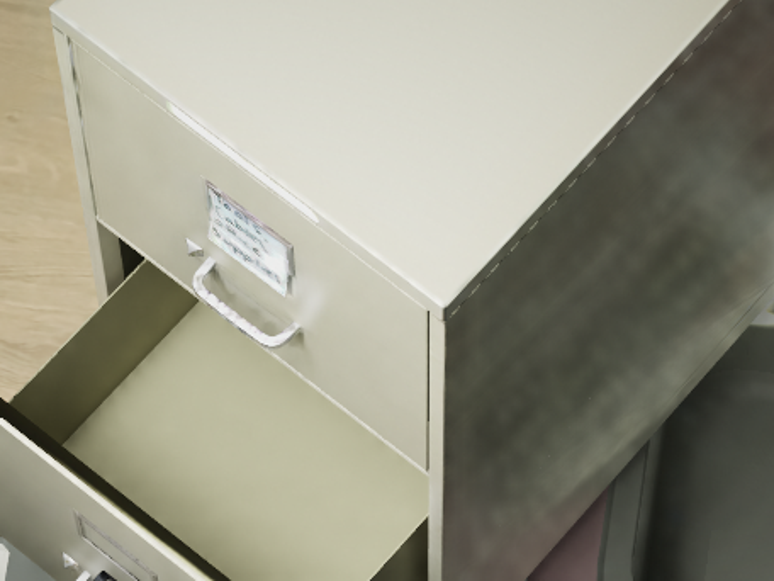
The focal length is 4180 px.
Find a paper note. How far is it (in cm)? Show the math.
Location: (263, 257)
Opposite edges: (210, 214), (288, 274)
Size in pixels = sqrt((288 - 210)^2 + (274 - 214)^2) = 98 px
Real size: about 7.8 cm
Depth = focal length * real size / size in pixels = 4180 * 7.8 / 98 = 332.7 cm
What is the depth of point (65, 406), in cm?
355.9
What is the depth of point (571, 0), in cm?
309.8
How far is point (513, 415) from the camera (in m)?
3.330
